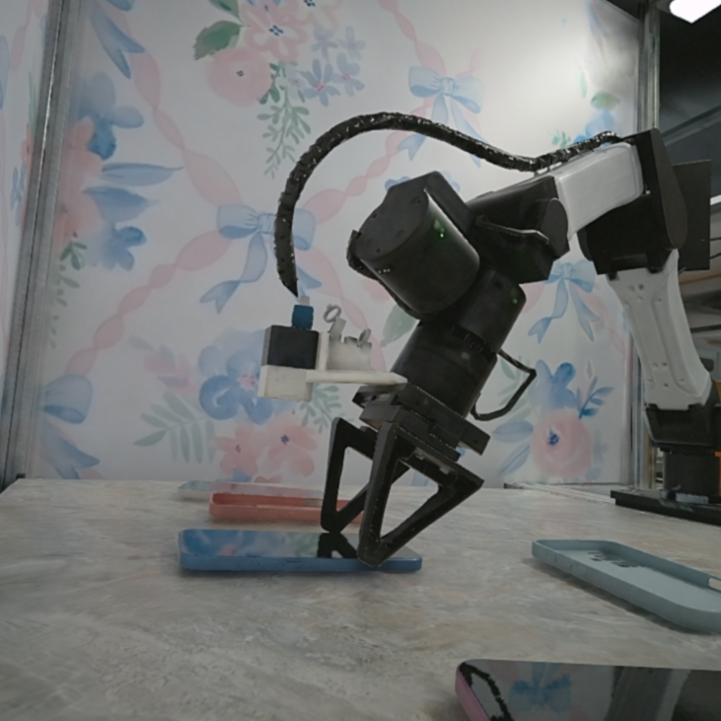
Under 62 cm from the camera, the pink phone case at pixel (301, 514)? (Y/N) Y
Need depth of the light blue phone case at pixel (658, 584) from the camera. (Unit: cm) 35.6
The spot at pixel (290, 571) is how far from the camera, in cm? 34.3
